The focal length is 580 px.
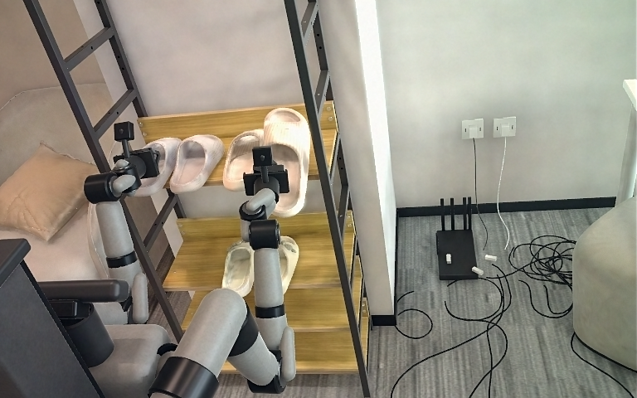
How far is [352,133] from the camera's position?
1676 mm

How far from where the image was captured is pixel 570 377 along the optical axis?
1.821 m

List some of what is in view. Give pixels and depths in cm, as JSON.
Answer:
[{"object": "slipper", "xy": [200, 163], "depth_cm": 152.0}, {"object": "router", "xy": [459, 254], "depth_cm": 232.3}, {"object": "shoe rack", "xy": [328, 325], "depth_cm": 176.1}]

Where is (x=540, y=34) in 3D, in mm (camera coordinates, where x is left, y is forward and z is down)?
(-802, 2082, -595)

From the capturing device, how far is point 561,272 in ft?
7.188

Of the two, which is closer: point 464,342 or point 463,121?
point 464,342

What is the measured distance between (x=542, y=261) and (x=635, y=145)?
1.908 feet

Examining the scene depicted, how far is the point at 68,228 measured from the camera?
2223mm

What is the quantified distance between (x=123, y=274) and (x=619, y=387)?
4.929ft

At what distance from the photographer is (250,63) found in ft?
5.214

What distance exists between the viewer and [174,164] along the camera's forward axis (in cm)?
155.5

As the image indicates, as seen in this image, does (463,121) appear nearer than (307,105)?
No

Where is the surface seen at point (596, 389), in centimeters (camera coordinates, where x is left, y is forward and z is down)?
(-85.7, 177.4, 58.6)

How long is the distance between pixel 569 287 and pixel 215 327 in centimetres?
161.7

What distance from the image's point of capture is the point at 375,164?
1.727 m

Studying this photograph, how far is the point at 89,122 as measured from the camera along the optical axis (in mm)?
1406

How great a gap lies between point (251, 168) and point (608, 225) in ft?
3.648

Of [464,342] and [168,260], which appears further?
[168,260]
